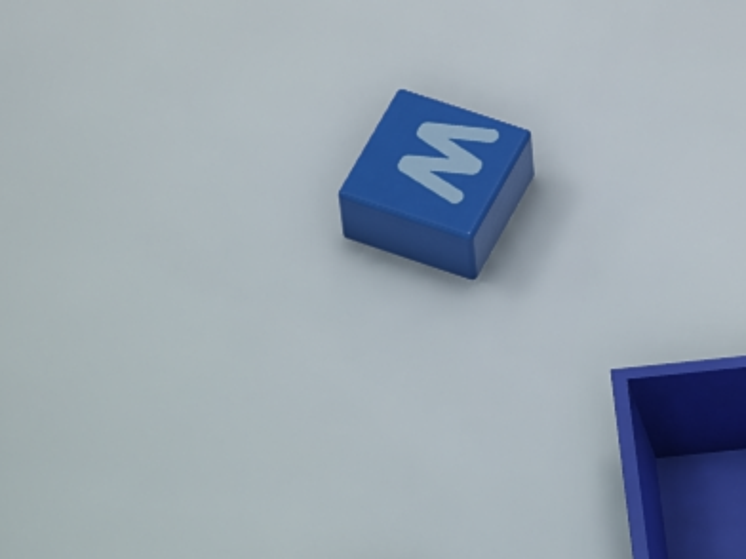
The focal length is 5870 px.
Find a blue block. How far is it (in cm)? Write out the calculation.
Position in the image: (440, 175)
Endpoints: (357, 157), (515, 210)
Span in the image = √((515 - 357)² + (210 - 157)²) = 167 px
Actual span ≈ 3.3 cm
Depth = focal length · actual span / span in the image = 5870 · 3.3 / 167 = 116.0 cm
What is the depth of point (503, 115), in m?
1.193
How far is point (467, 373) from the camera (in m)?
1.156
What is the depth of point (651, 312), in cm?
116.4
